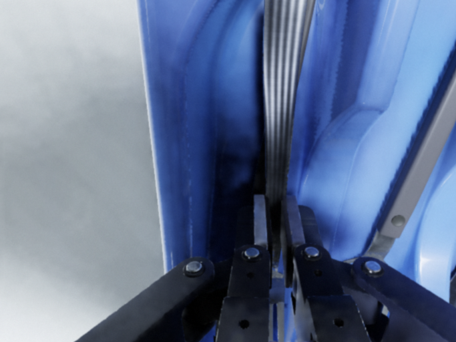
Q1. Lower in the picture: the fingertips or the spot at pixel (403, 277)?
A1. the spot at pixel (403, 277)

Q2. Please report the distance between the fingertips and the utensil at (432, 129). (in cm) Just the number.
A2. 7.9

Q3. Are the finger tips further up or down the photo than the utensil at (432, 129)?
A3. down

